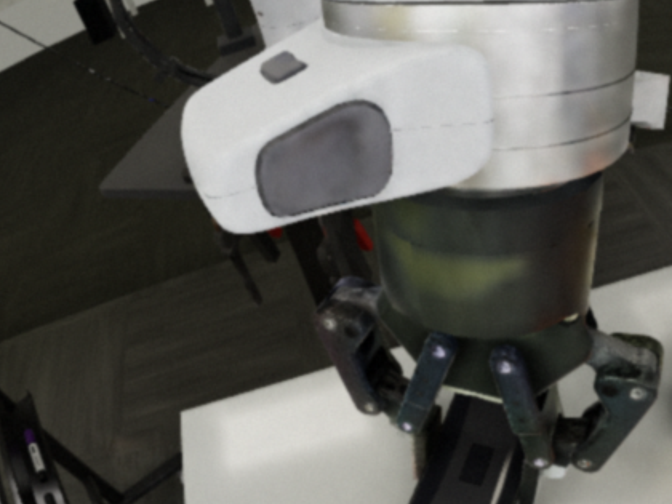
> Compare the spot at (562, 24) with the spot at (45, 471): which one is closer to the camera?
spot at (562, 24)
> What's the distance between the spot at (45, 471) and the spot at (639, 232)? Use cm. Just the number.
180
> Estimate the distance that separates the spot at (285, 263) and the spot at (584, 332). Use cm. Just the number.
187
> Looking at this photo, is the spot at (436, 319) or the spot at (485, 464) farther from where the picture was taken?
spot at (485, 464)
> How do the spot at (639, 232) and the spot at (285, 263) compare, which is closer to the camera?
spot at (639, 232)
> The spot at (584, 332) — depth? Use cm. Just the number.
19
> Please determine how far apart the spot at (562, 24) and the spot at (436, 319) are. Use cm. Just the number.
9
